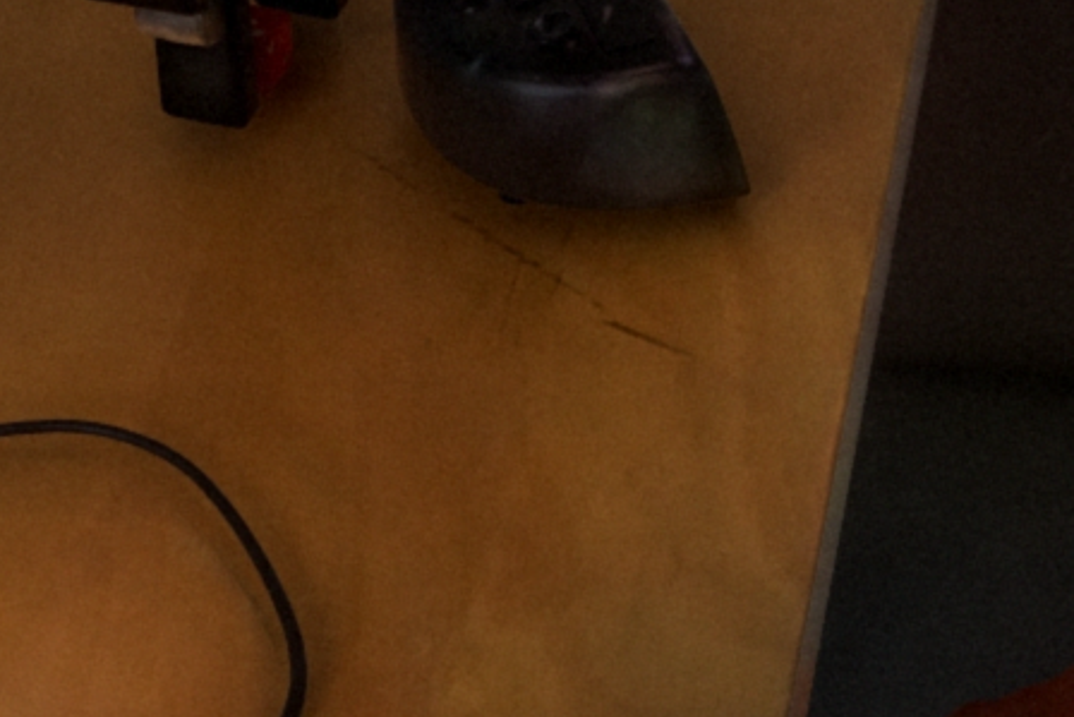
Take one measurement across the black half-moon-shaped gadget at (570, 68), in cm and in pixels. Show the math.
Actual size ≈ 6.0 cm
Endpoints: (436, 149), (670, 8)
Apparent size = √((670 − 436)² + (149 − 8)²) = 273 px
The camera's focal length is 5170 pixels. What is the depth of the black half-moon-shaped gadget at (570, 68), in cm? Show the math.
Distance from the camera = focal length × actual size ÷ apparent size = 5170 × 6.0 ÷ 273 = 113.6 cm
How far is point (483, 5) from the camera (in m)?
1.125
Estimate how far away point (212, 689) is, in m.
1.010
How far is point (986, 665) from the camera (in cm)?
135.2
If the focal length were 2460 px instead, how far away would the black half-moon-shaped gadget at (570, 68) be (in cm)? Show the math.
Distance from the camera = focal length × actual size ÷ apparent size = 2460 × 6.0 ÷ 273 = 54.1 cm
